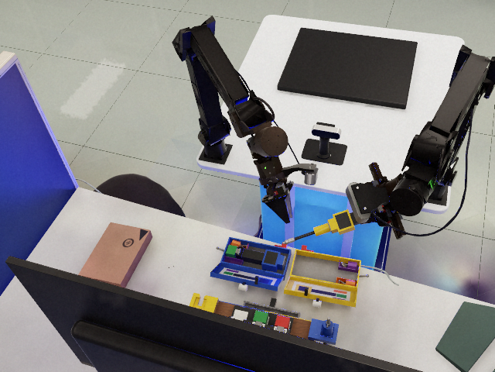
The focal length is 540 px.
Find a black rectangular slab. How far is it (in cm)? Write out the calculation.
Position in the image: (340, 77)
Edges: (288, 57), (411, 75)
Size in the image = sqrt((411 - 288)**2 + (75 - 57)**2) = 124 px
True size ~ 39.8 cm
Distance from the camera = focal length * true size / size in the image = 540 * 39.8 / 124 = 173.3 cm
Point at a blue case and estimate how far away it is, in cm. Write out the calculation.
Position in the image: (257, 273)
Edges: (220, 261), (286, 270)
Size in the image = sqrt((286 - 220)**2 + (270 - 261)**2) = 67 px
True size ~ 16.1 cm
Distance from the camera = focal length * true size / size in the image = 540 * 16.1 / 67 = 129.8 cm
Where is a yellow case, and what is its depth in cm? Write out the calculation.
Position in the image: (309, 266)
Edges: (290, 270), (357, 288)
Size in the image = sqrt((357 - 290)**2 + (288 - 270)**2) = 69 px
True size ~ 16.2 cm
Distance from the camera = focal length * true size / size in the image = 540 * 16.2 / 69 = 126.8 cm
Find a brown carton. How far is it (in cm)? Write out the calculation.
Position in the image: (114, 269)
Edges: (97, 243), (137, 265)
Size in the image = sqrt((137 - 97)**2 + (265 - 243)**2) = 46 px
True size ~ 11.6 cm
Distance from the camera = focal length * true size / size in the image = 540 * 11.6 / 46 = 136.2 cm
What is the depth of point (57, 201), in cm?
144.5
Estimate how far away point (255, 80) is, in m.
1.76
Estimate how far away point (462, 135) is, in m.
1.22
